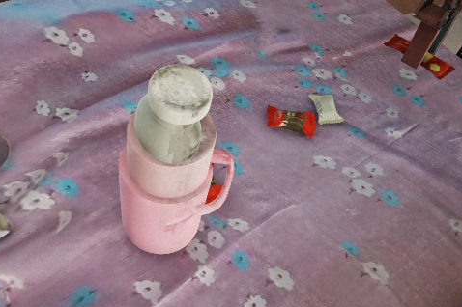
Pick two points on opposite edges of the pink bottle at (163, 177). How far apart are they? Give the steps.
True span ≈ 9.7 cm
Opposite edges: (118, 163), (226, 198)
Span in the image = sqrt((226 - 118)^2 + (198 - 163)^2) = 114 px
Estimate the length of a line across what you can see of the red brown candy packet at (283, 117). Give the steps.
True span ≈ 6.2 cm
Opposite edges: (266, 113), (314, 126)
Span in the image = sqrt((314 - 266)^2 + (126 - 113)^2) = 50 px
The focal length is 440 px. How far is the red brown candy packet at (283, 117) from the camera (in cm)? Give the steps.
Distance from the camera = focal length * true span / span in the image = 440 * 6.2 / 50 = 54.6 cm
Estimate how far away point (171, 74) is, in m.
0.310
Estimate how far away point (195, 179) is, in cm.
34.6
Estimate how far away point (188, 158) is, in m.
0.322
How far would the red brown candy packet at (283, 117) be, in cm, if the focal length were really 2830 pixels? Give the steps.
Distance from the camera = focal length * true span / span in the image = 2830 * 6.2 / 50 = 350.9 cm
